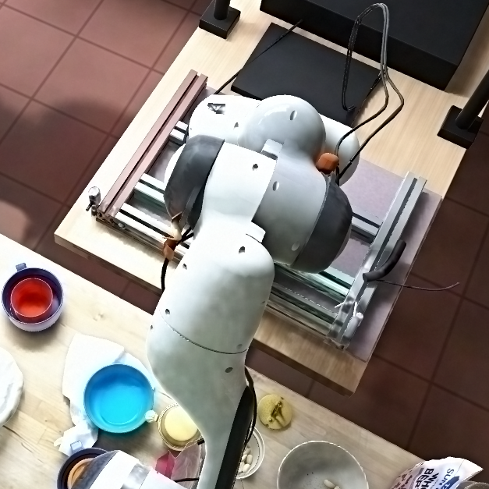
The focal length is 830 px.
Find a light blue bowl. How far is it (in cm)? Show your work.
Location: (108, 394)
Edge pixels: (93, 373), (143, 423)
Span in pixels = sqrt((143 - 93)**2 + (423 - 373)**2) = 71 px
Physical span ~ 11.6 cm
Depth = focal length * physical span / span in pixels = 830 * 11.6 / 71 = 135.6 cm
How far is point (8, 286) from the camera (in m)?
1.46
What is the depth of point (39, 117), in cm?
274.7
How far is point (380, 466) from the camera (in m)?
1.36
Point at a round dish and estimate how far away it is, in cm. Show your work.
Location: (350, 478)
Edge pixels: (276, 488), (368, 488)
Span in pixels = 368 - 276 = 92 px
Physical span ~ 14.2 cm
Depth = focal length * physical span / span in pixels = 830 * 14.2 / 92 = 128.1 cm
